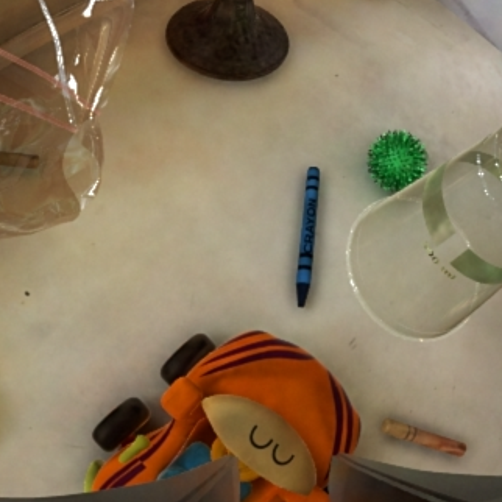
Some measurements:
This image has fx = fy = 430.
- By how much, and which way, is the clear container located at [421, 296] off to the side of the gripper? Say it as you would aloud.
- seventy-three millimetres right
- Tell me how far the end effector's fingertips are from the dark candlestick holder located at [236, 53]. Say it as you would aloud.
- two hundred sixty-one millimetres
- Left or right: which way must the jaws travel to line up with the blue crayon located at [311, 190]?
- right
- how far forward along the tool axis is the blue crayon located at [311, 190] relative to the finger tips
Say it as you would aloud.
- one hundred seventy-nine millimetres
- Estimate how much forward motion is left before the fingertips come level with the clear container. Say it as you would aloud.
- one hundred sixteen millimetres
